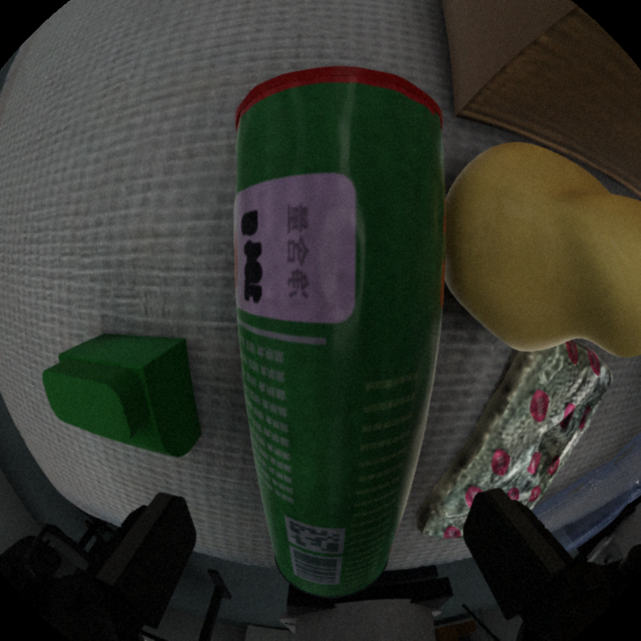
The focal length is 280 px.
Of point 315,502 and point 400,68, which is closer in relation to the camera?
point 315,502

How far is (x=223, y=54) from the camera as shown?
3.74 inches

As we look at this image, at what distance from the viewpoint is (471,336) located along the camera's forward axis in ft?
0.41

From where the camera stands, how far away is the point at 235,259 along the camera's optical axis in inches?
2.88

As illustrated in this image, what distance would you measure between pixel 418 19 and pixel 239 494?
313 millimetres

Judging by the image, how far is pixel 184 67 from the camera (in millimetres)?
96

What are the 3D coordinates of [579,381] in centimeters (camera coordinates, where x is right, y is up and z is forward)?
(13.9, -3.3, 10.2)

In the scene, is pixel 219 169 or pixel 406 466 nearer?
pixel 406 466

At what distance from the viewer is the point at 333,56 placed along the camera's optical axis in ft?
0.31

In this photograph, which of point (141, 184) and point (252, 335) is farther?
point (141, 184)

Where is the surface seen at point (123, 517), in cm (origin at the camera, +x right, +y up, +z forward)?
(-19.6, -19.6, 17.9)

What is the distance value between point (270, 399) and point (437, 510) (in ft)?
0.48

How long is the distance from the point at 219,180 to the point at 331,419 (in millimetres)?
112

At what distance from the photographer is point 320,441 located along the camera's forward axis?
6.6 centimetres

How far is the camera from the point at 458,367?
0.424 ft

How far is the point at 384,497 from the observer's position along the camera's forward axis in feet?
0.24

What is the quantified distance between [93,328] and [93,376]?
0.07 meters
